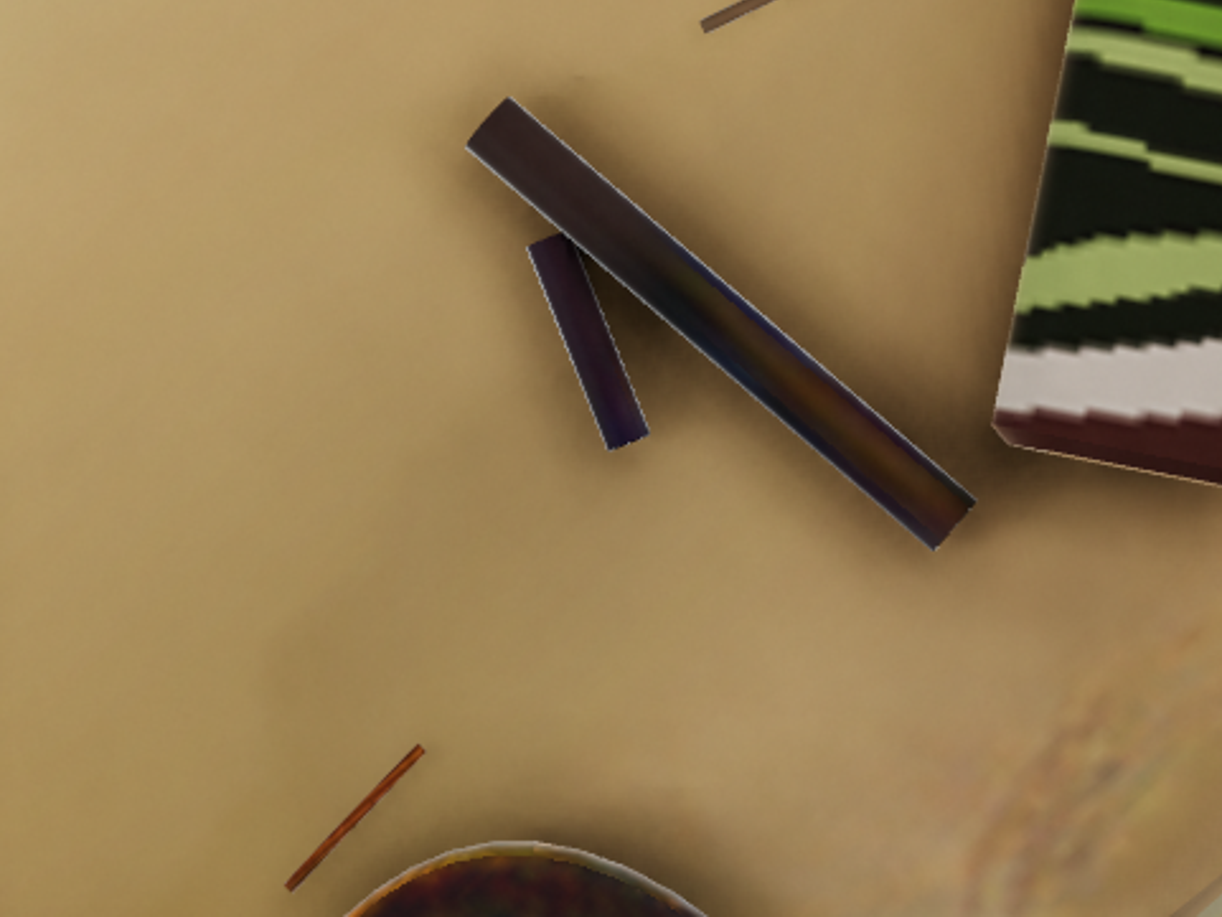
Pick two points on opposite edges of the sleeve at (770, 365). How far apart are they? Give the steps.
True size ≈ 4.8 cm
Endpoints: (485, 120), (955, 525)
Apparent size = √((955 − 485)² + (525 − 120)²) = 620 px
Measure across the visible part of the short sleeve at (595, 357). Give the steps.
True size ≈ 1.7 cm
Endpoints: (547, 236), (630, 443)
Apparent size = √((630 − 547)² + (443 − 236)²) = 223 px
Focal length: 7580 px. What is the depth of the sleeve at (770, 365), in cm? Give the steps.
Depth = focal length × true size / apparent size = 7580 × 4.8 / 620 = 58.7 cm
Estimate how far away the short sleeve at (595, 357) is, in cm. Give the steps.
Depth = focal length × true size / apparent size = 7580 × 1.7 / 223 = 57.8 cm
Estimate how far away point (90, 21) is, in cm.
59.7
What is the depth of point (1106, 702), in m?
0.592
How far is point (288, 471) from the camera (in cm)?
59.4
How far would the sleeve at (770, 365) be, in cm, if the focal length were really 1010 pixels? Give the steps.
Depth = focal length × true size / apparent size = 1010 × 4.8 / 620 = 7.8 cm
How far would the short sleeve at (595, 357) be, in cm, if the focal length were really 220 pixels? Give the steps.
Depth = focal length × true size / apparent size = 220 × 1.7 / 223 = 1.7 cm
